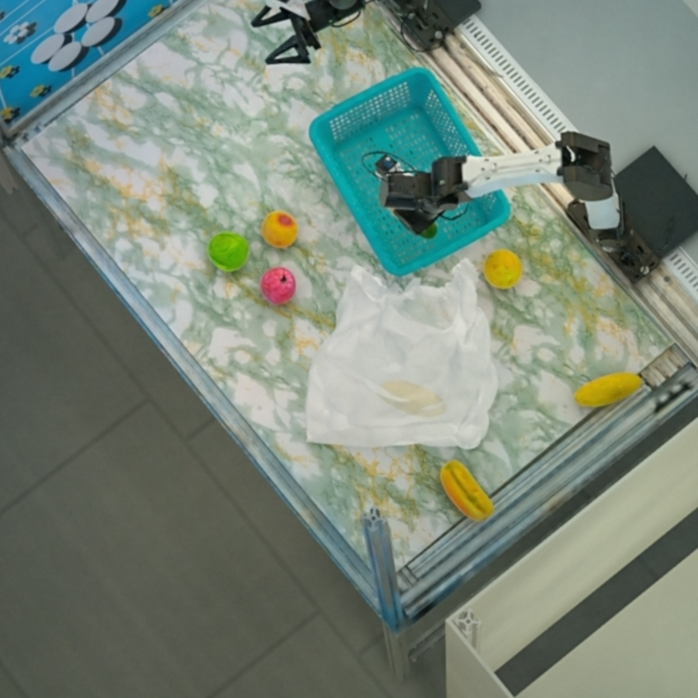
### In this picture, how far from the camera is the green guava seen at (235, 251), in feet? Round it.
Roughly 15 ft

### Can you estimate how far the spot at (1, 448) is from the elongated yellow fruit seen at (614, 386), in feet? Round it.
Roughly 5 ft

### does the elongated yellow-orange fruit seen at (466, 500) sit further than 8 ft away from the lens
Yes

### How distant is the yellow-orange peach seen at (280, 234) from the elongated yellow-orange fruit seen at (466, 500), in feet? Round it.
Roughly 2 ft

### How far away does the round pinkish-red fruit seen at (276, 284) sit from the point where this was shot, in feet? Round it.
Roughly 15 ft

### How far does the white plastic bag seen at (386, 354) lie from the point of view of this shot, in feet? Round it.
Roughly 14 ft

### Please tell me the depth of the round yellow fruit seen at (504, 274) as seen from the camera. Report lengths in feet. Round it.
Roughly 15 ft

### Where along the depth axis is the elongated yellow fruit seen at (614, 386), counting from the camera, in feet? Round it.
Roughly 15 ft

